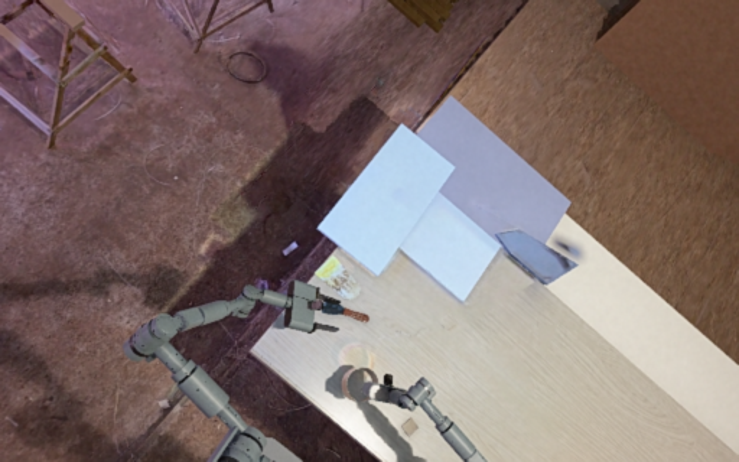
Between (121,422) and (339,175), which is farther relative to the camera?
(339,175)

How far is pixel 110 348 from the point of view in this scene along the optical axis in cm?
277.7

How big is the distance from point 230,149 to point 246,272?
2.338 feet

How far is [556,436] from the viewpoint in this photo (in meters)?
2.21

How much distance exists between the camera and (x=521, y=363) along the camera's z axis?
225.5cm

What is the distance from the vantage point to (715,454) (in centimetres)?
241.2

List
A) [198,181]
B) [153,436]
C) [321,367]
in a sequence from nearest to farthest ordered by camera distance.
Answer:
[321,367] < [153,436] < [198,181]

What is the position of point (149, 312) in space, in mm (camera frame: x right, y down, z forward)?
(-1097, 406, 2880)

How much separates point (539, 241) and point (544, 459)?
0.87m

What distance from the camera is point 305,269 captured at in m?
3.09

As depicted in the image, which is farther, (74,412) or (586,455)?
(74,412)

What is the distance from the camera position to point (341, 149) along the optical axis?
3.48 meters

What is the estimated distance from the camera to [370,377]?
2050 mm

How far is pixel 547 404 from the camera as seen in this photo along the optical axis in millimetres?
2237

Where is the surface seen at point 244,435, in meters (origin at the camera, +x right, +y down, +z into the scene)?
(-0.328, 0.536, 1.518)

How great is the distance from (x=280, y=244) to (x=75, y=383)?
3.912ft

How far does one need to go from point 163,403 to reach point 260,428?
0.48 meters
